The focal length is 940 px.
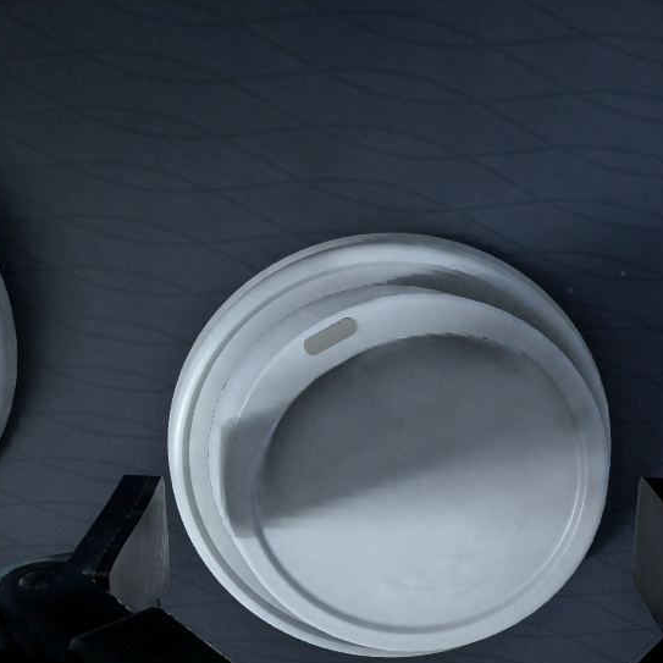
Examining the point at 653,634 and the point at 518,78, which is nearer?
the point at 518,78

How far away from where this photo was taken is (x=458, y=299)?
17.0 cm

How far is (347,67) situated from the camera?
0.582 feet

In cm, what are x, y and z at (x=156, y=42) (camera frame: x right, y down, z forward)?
(-3.2, -5.3, 17.7)

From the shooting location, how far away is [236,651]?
0.208m

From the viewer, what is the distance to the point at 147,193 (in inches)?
7.24

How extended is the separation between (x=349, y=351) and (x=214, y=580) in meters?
0.067

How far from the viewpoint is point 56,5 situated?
0.176m

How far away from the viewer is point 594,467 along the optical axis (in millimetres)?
176

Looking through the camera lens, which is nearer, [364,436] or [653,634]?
[364,436]

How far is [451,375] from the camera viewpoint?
17.6 cm

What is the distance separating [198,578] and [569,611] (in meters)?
0.082

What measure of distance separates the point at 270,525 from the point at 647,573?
0.071 meters

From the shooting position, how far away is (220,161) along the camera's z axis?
18.2 cm

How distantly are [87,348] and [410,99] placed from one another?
8.1 cm

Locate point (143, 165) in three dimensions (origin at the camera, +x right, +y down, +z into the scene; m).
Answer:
(-0.036, -0.032, 0.183)

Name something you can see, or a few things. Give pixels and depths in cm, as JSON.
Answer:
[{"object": "cup lid", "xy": [470, 525], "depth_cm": 18.1}]
